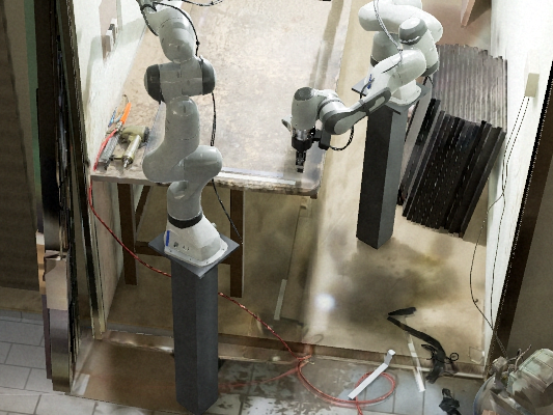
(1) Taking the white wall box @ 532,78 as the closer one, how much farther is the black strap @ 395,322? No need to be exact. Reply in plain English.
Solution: The gap is 0.9 m.
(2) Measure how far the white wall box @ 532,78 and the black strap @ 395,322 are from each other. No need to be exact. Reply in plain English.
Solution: That's roughly 1.3 m.
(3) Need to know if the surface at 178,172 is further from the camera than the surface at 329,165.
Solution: no
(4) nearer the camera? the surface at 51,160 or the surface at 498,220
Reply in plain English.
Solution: Looks like the surface at 51,160.
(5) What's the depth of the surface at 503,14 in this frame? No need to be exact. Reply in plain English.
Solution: The camera is 5.9 m from the surface at 503,14.
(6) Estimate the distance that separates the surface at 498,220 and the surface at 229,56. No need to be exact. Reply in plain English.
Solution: The distance is about 1.3 m.
